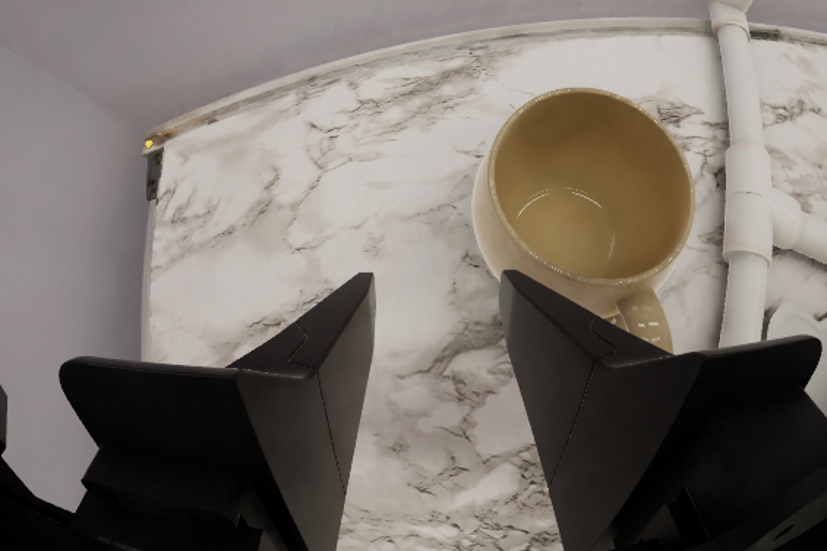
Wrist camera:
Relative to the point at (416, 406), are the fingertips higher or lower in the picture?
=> higher
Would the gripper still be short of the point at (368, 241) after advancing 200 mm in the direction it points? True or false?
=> false
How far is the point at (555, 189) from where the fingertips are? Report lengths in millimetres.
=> about 154 mm
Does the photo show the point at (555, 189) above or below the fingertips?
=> above
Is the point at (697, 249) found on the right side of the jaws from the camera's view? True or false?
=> true
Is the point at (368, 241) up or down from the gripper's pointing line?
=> down
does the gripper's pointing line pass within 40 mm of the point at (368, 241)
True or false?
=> false
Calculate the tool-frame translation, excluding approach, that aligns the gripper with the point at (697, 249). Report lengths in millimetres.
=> 170 mm right; 29 mm down
